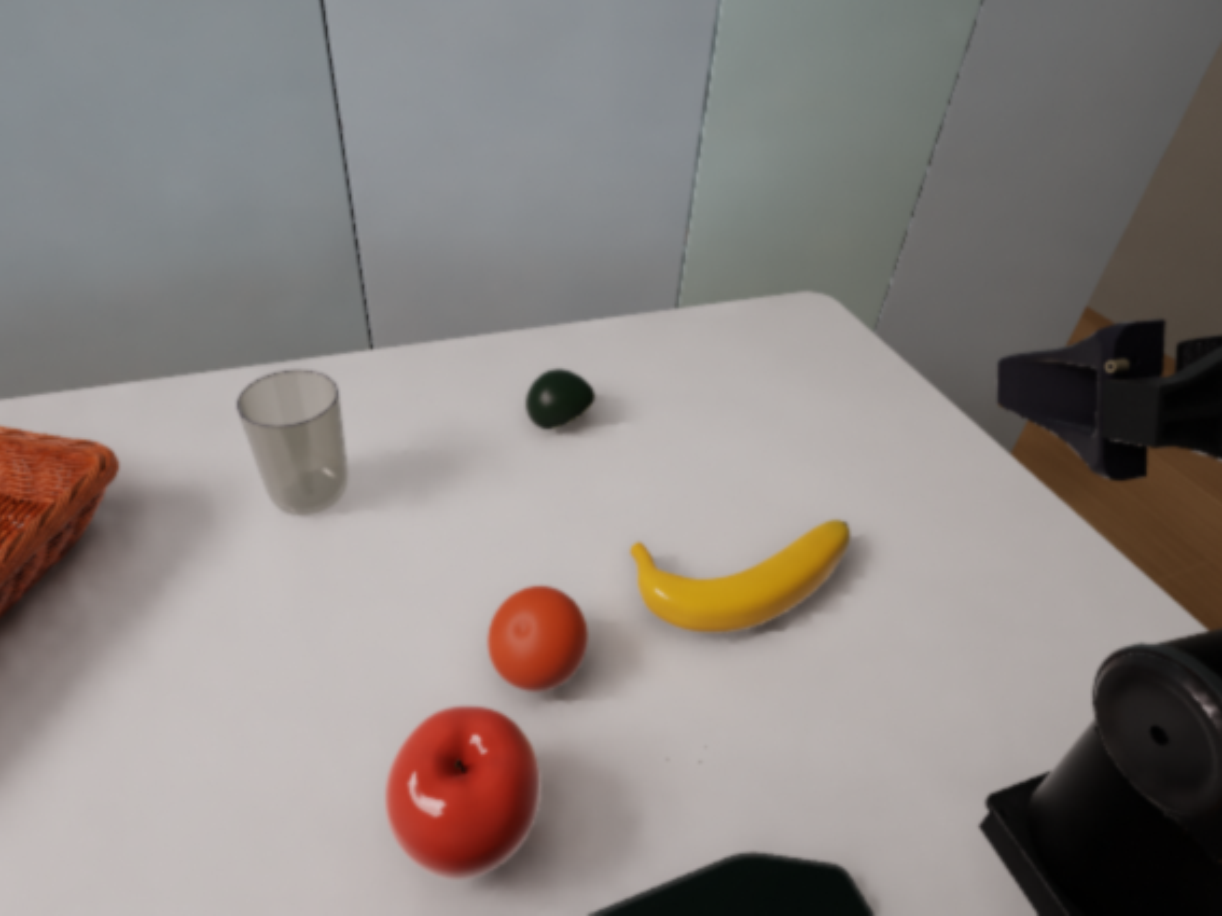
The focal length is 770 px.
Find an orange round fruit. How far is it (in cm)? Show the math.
Location: (550, 641)
Edges: (537, 586), (537, 691)
Apparent size = 691 - 586 = 105 px
Real size ≈ 6.3 cm
Depth = focal length · real size / apparent size = 770 · 6.3 / 105 = 46.2 cm
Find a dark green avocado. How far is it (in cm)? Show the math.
Location: (548, 404)
Edges: (528, 412), (588, 382)
Apparent size = √((588 - 528)² + (412 - 382)²) = 67 px
Real size ≈ 6.0 cm
Depth = focal length · real size / apparent size = 770 · 6.0 / 67 = 69.0 cm
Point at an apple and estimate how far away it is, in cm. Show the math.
Location: (488, 794)
Edges: (385, 793), (540, 793)
Apparent size = 540 - 385 = 155 px
Real size ≈ 7.6 cm
Depth = focal length · real size / apparent size = 770 · 7.6 / 155 = 37.8 cm
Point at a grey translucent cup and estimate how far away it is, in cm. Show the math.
Location: (292, 458)
Edges: (278, 373), (324, 510)
Apparent size = √((324 - 278)² + (510 - 373)²) = 145 px
Real size ≈ 11.0 cm
Depth = focal length · real size / apparent size = 770 · 11.0 / 145 = 58.4 cm
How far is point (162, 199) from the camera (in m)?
0.747
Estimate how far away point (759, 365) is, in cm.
82.1
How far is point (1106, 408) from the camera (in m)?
0.257
